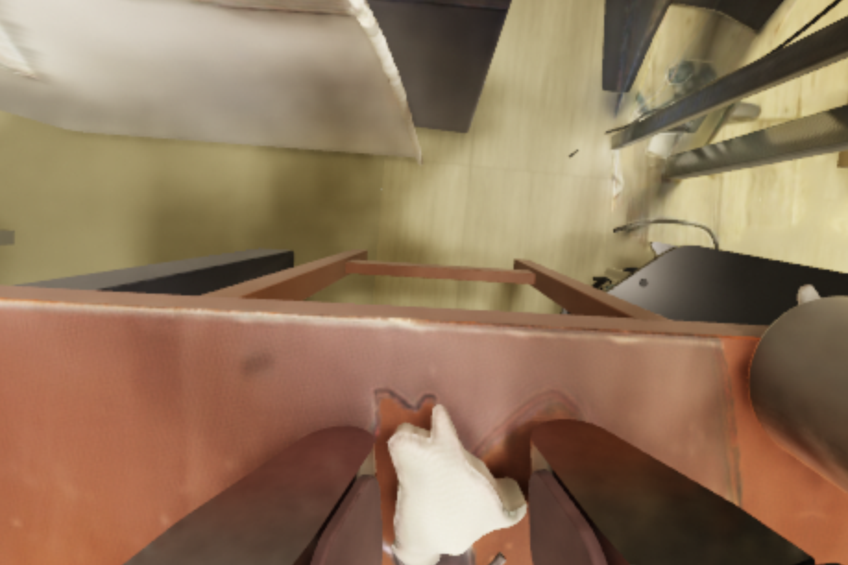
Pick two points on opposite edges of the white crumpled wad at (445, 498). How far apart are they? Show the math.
Actual size ≈ 3.1 cm
Opposite edges: (392, 550), (484, 463)
Apparent size = √((484 − 392)² + (550 − 463)²) = 127 px
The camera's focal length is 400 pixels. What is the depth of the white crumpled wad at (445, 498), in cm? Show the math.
Distance from the camera = focal length × actual size / apparent size = 400 × 3.1 / 127 = 9.8 cm
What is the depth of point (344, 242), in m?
0.850
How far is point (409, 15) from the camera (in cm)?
37.0
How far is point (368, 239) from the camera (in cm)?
85.0
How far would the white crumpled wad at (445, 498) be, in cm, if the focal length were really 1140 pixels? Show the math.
Distance from the camera = focal length × actual size / apparent size = 1140 × 3.1 / 127 = 27.8 cm
